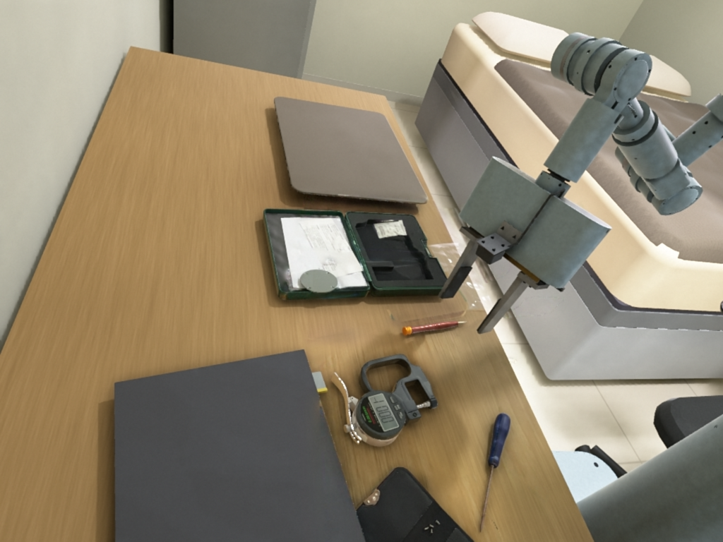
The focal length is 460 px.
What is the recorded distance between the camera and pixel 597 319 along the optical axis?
1.486m

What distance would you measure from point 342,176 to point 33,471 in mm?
604

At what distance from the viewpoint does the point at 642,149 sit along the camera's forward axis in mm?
588

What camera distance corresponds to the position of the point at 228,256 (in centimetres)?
65.1

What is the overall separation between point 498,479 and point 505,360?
17.8 cm

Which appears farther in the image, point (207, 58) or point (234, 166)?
point (207, 58)

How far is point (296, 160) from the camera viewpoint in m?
0.828

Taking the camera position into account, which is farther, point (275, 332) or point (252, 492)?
point (275, 332)

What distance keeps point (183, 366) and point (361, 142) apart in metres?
0.596

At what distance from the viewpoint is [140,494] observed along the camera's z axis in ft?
1.303

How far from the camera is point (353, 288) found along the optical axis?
65.7cm

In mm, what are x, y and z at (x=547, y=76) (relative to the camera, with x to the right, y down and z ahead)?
(862, -902, 2155)

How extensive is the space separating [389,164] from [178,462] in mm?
658

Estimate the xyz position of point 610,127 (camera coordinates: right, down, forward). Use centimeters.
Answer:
(25.8, -14.9, 48.2)

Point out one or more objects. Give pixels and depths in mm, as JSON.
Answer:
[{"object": "green open carrying case", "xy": [414, 260], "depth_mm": 746}, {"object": "small white packet", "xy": [399, 227], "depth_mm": 780}, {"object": "blue screwdriver", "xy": [494, 459], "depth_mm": 521}, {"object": "dark grey digital thickness gauge", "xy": [387, 415], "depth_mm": 510}]

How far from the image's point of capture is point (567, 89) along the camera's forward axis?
2073mm

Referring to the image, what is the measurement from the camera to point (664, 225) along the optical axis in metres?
1.348

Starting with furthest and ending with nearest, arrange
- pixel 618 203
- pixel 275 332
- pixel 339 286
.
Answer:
pixel 618 203
pixel 339 286
pixel 275 332
